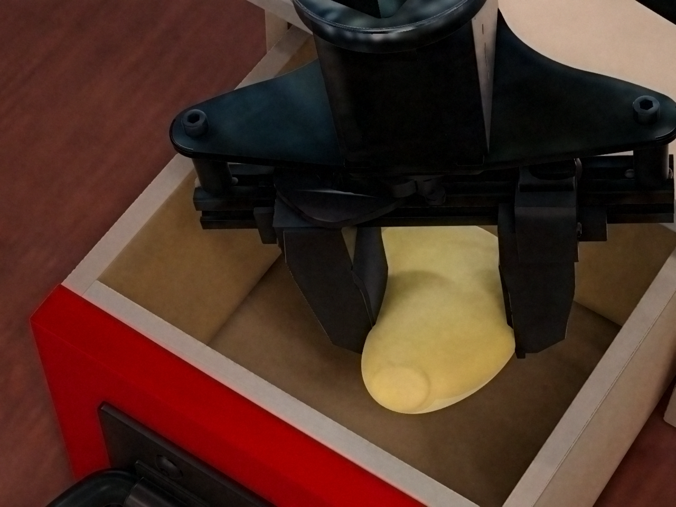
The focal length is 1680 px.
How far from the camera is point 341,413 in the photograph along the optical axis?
442 mm

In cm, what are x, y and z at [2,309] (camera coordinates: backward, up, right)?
(-46.7, -1.5, -9.3)

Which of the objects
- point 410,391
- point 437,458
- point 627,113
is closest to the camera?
point 627,113

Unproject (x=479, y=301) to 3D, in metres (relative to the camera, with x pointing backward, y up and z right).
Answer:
(-0.363, -0.010, 0.031)

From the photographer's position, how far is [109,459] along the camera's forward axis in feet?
1.30

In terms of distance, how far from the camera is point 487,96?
0.32 m

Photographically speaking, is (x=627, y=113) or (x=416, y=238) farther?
(x=416, y=238)

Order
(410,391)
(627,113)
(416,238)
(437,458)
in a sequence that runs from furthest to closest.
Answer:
(437,458) > (416,238) > (410,391) > (627,113)

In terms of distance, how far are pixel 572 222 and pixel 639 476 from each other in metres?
0.13

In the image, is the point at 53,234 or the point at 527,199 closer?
the point at 527,199

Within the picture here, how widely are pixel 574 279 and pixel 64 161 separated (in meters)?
0.20

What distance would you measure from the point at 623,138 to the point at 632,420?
119 millimetres

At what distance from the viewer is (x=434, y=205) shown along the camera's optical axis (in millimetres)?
344

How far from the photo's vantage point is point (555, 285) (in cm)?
34.7

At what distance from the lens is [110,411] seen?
0.38m

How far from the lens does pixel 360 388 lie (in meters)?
0.45

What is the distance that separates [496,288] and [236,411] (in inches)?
2.49

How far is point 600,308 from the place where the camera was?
0.46 m

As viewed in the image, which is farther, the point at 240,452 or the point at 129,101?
the point at 129,101

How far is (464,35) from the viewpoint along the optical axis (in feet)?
0.97

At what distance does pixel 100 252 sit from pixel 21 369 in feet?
0.30

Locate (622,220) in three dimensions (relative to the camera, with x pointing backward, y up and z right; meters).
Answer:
(-0.341, 0.007, 0.058)

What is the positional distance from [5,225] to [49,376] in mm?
107
